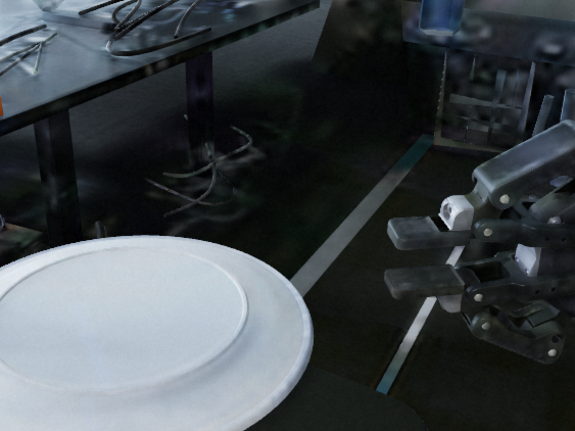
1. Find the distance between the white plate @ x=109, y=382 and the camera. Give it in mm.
312
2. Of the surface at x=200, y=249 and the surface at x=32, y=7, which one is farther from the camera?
surface at x=32, y=7
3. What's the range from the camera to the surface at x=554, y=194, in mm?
379
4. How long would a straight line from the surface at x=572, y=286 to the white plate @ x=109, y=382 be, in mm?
236
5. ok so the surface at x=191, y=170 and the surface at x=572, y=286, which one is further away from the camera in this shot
surface at x=191, y=170
